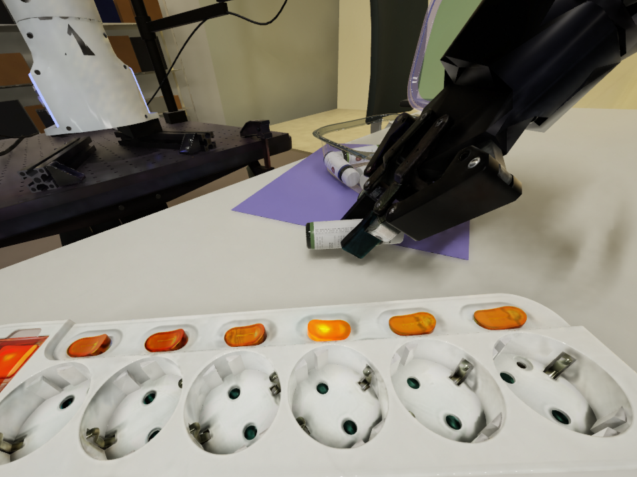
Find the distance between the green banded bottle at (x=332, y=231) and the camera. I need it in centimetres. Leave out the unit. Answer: 20.5
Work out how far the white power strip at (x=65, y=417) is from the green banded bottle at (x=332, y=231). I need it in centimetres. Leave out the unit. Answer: 19.0
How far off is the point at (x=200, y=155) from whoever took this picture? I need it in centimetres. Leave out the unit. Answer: 42.9
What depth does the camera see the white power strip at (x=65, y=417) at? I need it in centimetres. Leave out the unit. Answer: 9.5
